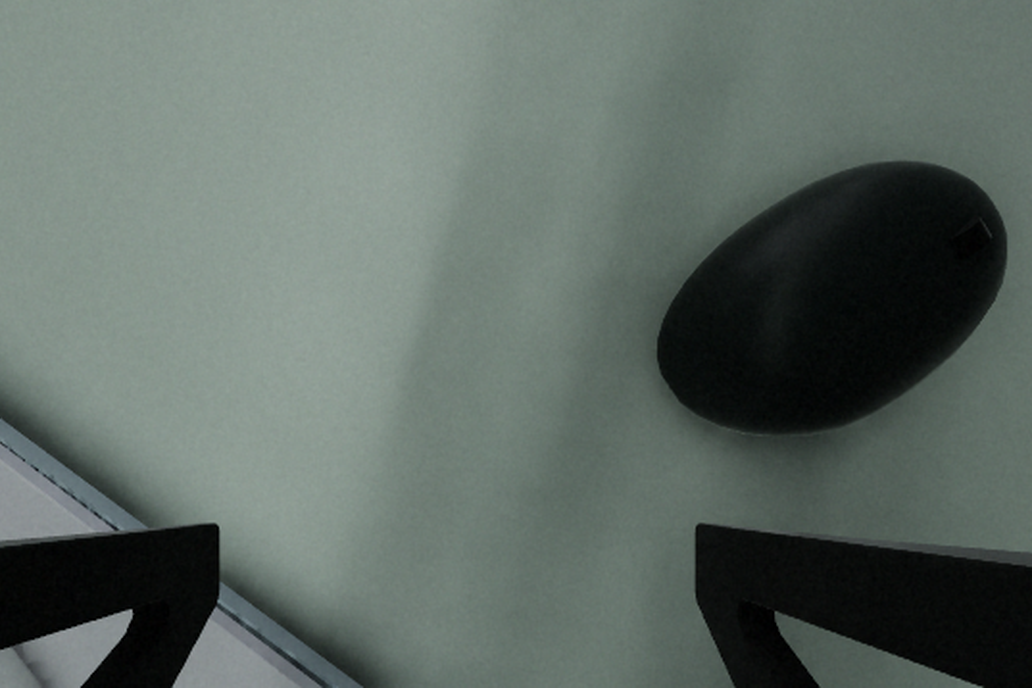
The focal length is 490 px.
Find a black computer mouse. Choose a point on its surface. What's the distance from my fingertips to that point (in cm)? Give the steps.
Where the fingertips would meet: pixel (457, 559), depth ≈ 8.9 cm
Black computer mouse: pixel (775, 319), depth ≈ 12.0 cm
Forward = object depth - fingertip depth = 12.0 - 8.9 = 3.1 cm
Right of the fingertips ≈ 7.7 cm
Down from the fingertips ≈ -4.3 cm
Distance = sqrt(forward^2 + right^2 + down^2) = sqrt(3.1^2 + 7.7^2 + (-4.3)^2) = 9.3 cm
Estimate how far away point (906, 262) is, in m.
0.120
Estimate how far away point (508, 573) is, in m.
0.154
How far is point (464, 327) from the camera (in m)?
0.153
